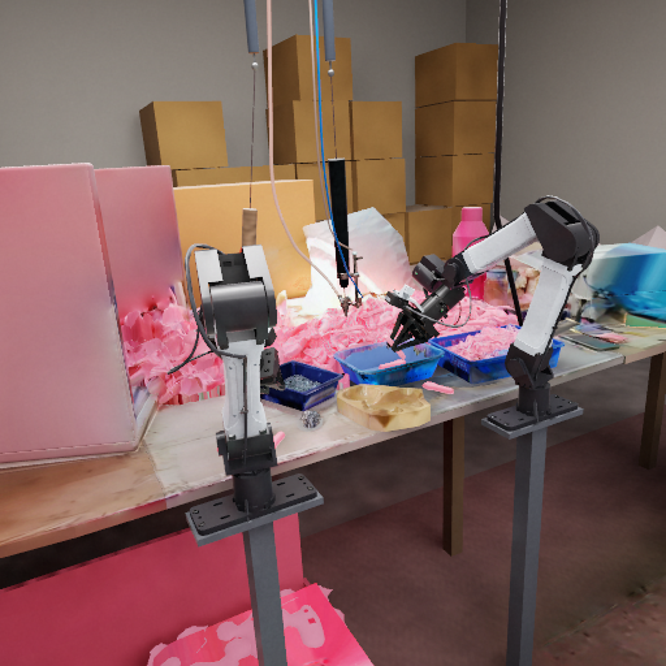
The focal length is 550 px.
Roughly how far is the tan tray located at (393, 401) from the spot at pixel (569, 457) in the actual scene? 4.7 feet
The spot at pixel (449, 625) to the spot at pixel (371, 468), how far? 2.8 feet
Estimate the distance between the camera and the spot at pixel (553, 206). 3.5 feet
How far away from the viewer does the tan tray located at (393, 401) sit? 4.1 feet
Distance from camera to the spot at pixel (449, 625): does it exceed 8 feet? no
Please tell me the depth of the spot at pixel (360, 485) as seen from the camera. 7.3 feet
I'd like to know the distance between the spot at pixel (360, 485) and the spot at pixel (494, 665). 2.9 feet
